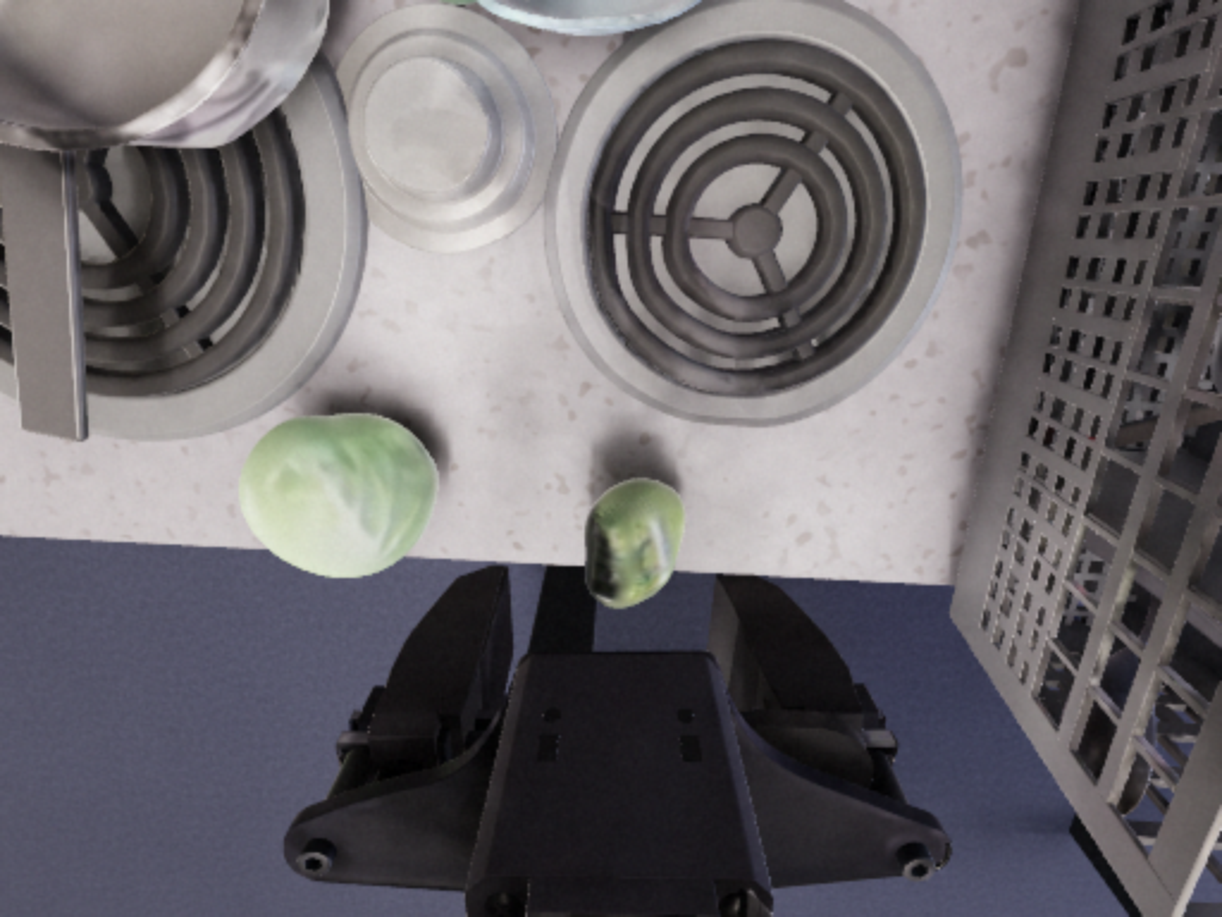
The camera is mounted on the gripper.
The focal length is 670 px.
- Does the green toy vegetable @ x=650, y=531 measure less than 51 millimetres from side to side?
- Yep
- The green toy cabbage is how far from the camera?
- 176 millimetres
